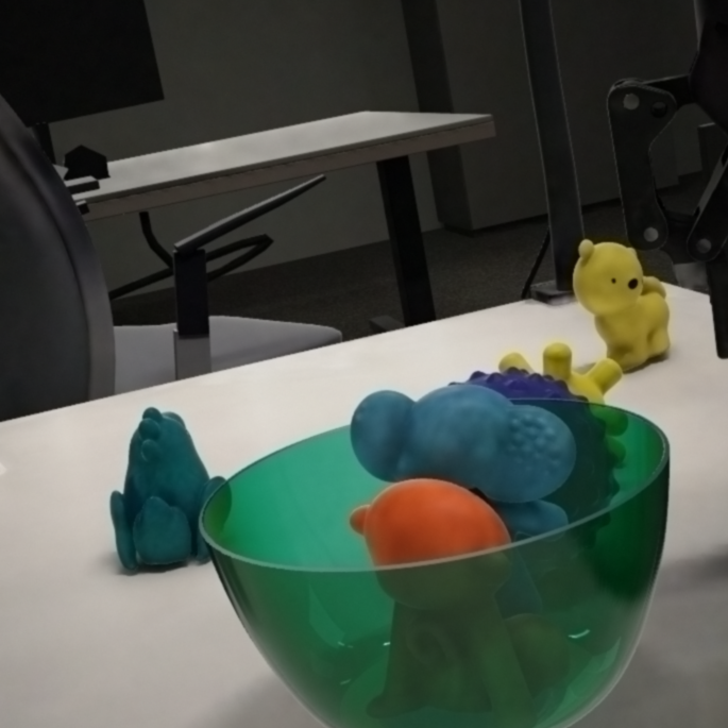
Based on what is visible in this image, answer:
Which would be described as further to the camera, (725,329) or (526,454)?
(725,329)

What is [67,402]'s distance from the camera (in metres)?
1.840

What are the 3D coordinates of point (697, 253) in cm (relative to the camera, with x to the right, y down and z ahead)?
(11.9, -3.9, 48.5)

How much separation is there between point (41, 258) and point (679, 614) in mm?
1437

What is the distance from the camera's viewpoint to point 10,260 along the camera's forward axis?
1.828m

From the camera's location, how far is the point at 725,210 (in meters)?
0.479

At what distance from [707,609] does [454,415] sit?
0.125 meters

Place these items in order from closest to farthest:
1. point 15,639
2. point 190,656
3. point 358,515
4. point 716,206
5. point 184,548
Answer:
point 358,515
point 716,206
point 190,656
point 15,639
point 184,548

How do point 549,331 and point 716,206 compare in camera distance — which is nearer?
point 716,206

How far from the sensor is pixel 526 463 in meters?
0.457

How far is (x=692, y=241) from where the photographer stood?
48.5 cm

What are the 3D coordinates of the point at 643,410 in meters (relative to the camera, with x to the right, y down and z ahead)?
(0.152, 0.025, 0.739)

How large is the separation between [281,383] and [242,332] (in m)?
1.242

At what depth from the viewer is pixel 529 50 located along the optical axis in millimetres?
994

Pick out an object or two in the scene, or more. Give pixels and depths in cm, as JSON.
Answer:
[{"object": "yellow toy", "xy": [602, 277], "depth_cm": 79.4}, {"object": "dark teal toy", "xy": [155, 519], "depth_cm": 62.8}]

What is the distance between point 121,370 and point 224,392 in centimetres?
114.6

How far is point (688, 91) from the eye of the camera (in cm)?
47.8

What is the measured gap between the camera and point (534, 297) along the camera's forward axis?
1.060m
